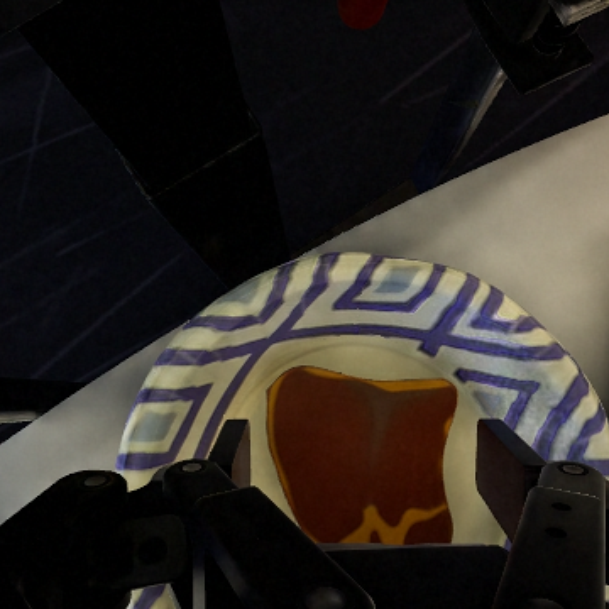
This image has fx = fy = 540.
measured fingertip distance to the point at (129, 2) = 170 millimeters
sideways move to the point at (589, 274) = Right: 91 millimeters
Aim at the point at (589, 274) image vertical direction = Up
the point at (589, 274) approach-axis distance ahead of gripper = 46 millimeters
